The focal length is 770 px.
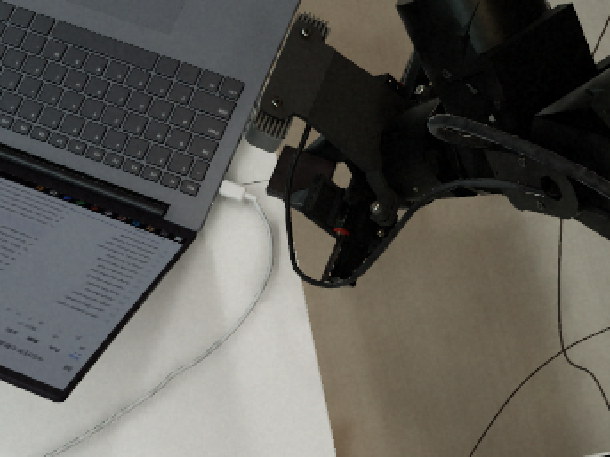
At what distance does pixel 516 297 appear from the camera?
4.491 ft

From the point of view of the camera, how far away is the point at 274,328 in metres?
0.573

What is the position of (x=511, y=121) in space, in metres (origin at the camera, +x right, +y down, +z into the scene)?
(0.092, -0.047, 0.363)

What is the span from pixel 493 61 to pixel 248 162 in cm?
29.8

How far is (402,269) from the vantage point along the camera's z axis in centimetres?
138.0

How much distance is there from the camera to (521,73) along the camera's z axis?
1.171ft

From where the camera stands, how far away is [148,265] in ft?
1.738

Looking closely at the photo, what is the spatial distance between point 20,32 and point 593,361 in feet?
3.539

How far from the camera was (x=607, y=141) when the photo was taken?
304 mm

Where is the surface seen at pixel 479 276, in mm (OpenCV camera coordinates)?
(304, 89, 1380)

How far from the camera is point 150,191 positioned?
593 millimetres

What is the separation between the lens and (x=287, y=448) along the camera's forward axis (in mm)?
542

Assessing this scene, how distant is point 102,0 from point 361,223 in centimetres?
33.4

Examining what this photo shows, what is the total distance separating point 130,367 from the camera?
1.834 ft

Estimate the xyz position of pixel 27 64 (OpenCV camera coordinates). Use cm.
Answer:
(-22.7, -13.2, 62.6)
